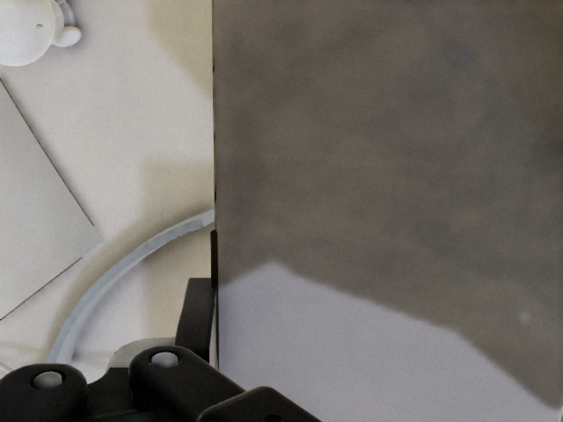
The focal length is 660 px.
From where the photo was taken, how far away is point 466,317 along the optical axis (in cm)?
13.2

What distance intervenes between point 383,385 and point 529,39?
76mm

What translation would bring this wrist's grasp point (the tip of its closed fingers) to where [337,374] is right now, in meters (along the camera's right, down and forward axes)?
(-0.013, 0.014, -0.027)

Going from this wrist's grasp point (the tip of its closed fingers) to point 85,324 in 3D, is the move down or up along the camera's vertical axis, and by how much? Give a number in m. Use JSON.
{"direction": "down", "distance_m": 0.055}

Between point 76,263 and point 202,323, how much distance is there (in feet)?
1.086

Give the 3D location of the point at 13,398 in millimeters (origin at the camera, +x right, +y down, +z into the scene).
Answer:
(-41, 29, 101)

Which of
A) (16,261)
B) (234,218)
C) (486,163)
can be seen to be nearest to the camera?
(486,163)

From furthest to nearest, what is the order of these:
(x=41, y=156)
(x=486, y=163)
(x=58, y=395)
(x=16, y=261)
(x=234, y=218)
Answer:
(x=16, y=261) > (x=41, y=156) > (x=234, y=218) > (x=486, y=163) > (x=58, y=395)

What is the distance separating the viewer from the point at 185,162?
0.396 meters

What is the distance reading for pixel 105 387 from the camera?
11.5 cm

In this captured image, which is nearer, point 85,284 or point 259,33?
point 259,33

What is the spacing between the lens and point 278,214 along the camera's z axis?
0.461 ft

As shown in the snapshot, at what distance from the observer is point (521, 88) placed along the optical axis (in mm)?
119

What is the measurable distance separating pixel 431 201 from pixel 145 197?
30.4 centimetres

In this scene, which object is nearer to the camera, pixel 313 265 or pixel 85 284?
pixel 313 265

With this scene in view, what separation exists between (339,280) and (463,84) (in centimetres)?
4.7

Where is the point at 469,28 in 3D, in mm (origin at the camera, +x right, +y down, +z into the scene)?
(34, -33, 120)

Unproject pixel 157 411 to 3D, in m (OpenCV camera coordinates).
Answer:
(-0.020, 0.032, 0.105)

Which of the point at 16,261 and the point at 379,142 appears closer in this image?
the point at 379,142

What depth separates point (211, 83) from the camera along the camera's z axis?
14.87 inches

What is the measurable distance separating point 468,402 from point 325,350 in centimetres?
3.1

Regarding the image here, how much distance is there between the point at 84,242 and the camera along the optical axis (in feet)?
1.414

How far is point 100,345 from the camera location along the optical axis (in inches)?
17.77

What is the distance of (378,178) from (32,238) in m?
0.364

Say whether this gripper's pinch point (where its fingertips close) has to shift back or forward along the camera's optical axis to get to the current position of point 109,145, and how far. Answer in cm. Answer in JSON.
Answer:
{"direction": "forward", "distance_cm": 23.7}

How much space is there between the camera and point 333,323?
0.142 meters

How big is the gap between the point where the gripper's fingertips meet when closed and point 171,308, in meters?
0.275
